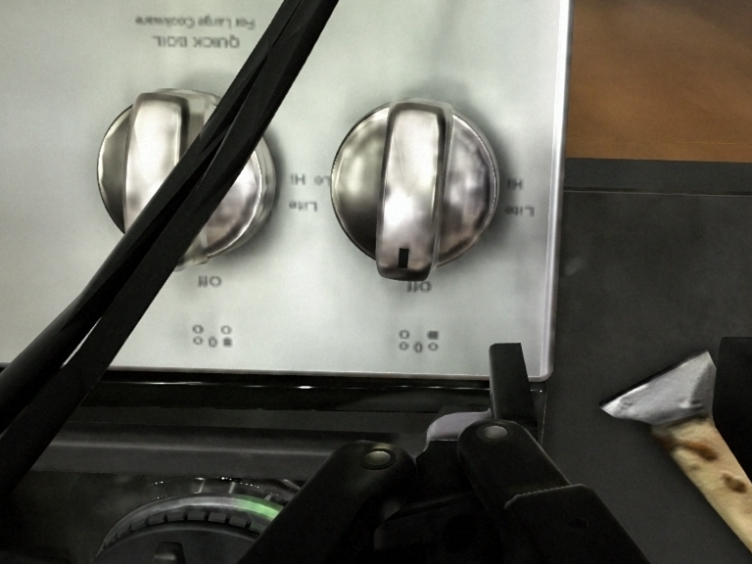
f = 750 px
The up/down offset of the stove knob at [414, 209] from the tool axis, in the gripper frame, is 3 cm up.
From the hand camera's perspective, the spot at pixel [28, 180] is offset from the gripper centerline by 3 cm up.
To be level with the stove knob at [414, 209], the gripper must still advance 5 cm.
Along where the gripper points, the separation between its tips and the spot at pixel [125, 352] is 8 cm.
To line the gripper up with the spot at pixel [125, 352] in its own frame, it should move 15 cm left and 3 cm down.
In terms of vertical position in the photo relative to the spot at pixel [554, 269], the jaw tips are further down.
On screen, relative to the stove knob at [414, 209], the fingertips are lower.
